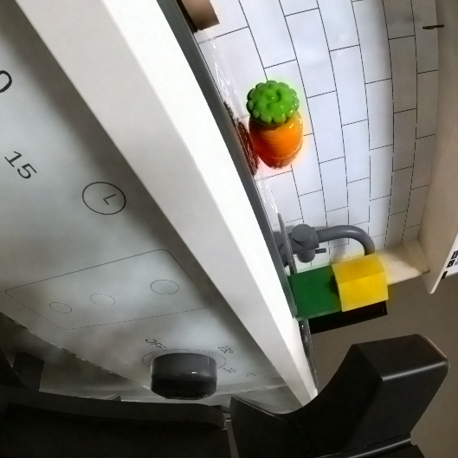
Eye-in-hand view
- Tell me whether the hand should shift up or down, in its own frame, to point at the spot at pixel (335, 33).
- up
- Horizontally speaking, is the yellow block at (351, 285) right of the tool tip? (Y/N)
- Y
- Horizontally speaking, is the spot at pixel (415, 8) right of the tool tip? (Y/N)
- Y
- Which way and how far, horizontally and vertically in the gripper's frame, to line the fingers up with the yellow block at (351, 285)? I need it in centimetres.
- right: 13.5 cm and up: 1.9 cm
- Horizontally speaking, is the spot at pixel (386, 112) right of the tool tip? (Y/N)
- Y
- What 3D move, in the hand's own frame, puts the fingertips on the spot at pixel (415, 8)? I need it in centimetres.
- right: 25.0 cm, up: 28.6 cm and forward: 16.0 cm
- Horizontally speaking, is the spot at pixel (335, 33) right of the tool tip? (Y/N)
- Y
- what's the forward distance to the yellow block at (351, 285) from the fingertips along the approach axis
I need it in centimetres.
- 8.2 cm
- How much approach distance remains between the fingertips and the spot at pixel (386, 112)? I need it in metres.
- 0.228 m
